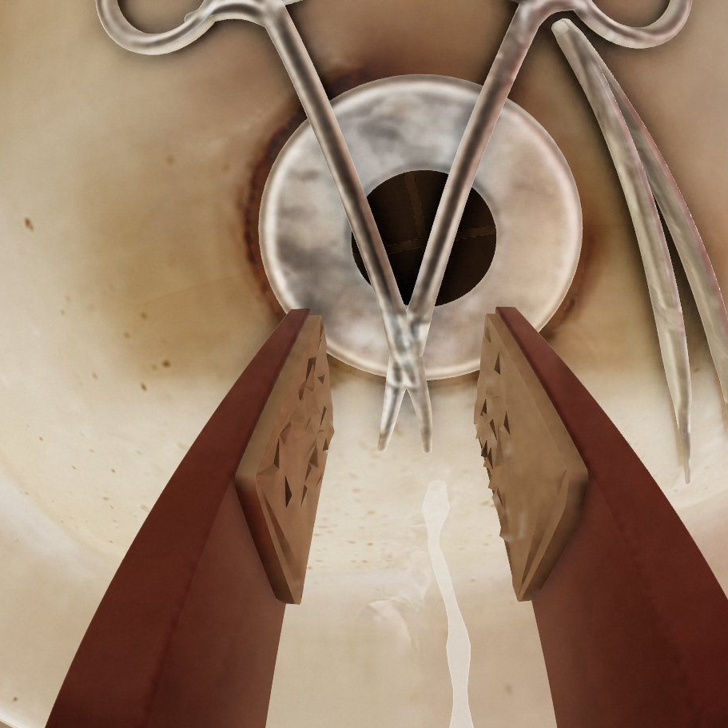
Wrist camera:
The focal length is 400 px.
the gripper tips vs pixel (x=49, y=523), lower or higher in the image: higher
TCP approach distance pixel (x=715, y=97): 0.6 cm
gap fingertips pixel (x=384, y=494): 4.7 cm
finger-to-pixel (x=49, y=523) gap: 17.1 cm
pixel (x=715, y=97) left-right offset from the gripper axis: right by 5.9 cm
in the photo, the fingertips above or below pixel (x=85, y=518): above
